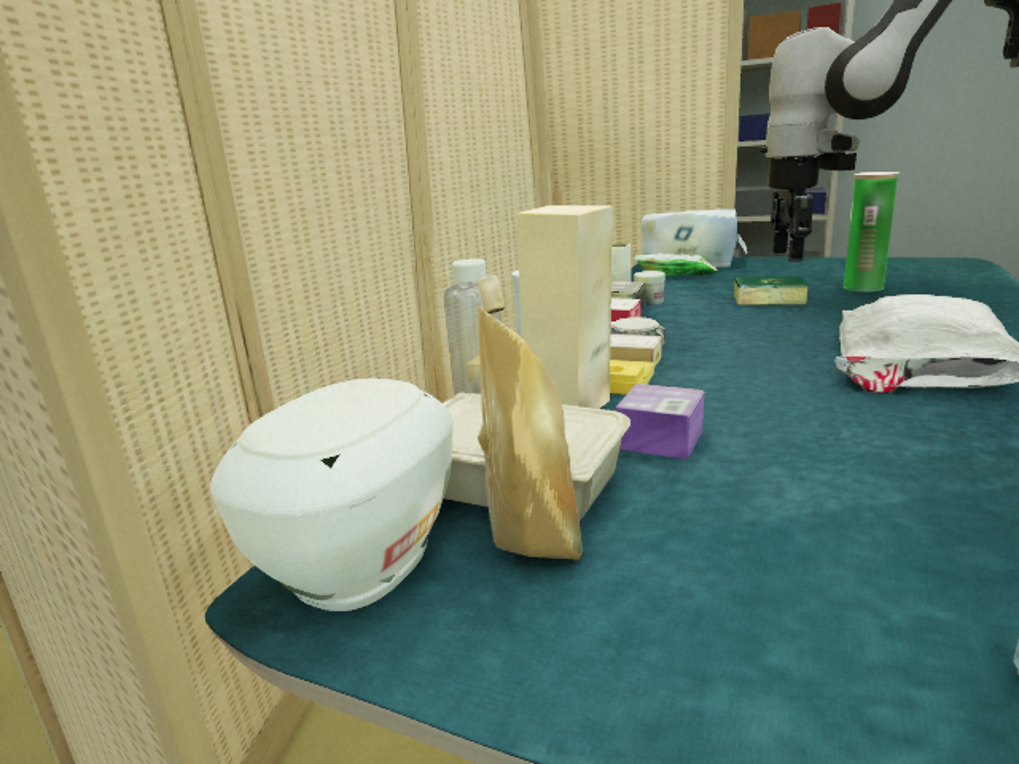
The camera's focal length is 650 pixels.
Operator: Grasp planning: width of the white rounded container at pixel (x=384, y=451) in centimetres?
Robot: roughly 14.3 cm
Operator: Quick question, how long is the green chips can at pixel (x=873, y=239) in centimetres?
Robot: roughly 18.5 cm
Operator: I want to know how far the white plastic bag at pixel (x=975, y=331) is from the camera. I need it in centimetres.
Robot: roughly 71.1 cm
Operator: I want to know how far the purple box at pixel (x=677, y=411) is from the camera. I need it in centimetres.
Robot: roughly 59.3 cm
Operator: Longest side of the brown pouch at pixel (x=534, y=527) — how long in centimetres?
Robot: roughly 16.1 cm
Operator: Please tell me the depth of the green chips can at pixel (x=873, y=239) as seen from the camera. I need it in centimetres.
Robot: roughly 110.2 cm
